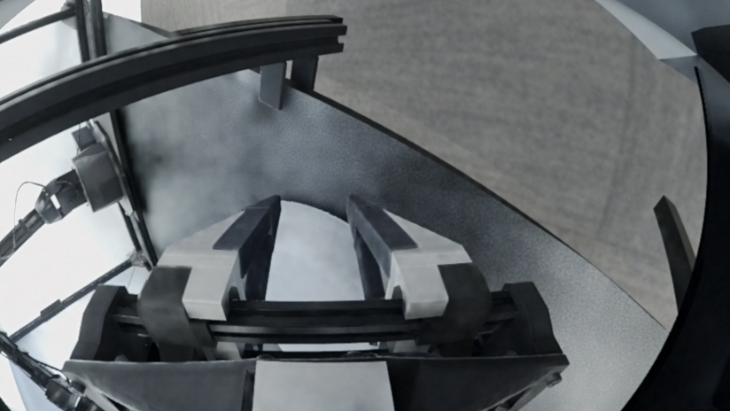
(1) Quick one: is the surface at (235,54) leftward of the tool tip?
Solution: yes
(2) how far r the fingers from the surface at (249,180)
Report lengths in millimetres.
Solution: about 109 millimetres
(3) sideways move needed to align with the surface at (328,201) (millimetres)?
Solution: right: 9 millimetres
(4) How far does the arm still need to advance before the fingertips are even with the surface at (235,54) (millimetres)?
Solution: about 30 millimetres
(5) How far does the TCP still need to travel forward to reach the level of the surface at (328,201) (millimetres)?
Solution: about 30 millimetres
